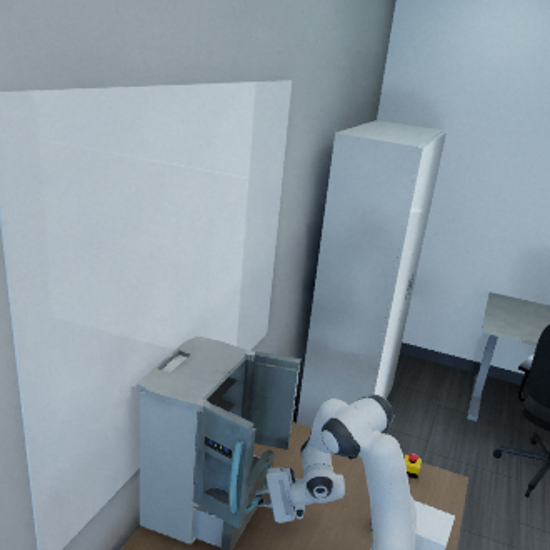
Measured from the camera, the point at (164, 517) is 1.87 m away.
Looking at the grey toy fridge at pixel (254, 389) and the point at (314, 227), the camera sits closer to the grey toy fridge at pixel (254, 389).
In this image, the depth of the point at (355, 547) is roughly 1.92 m.
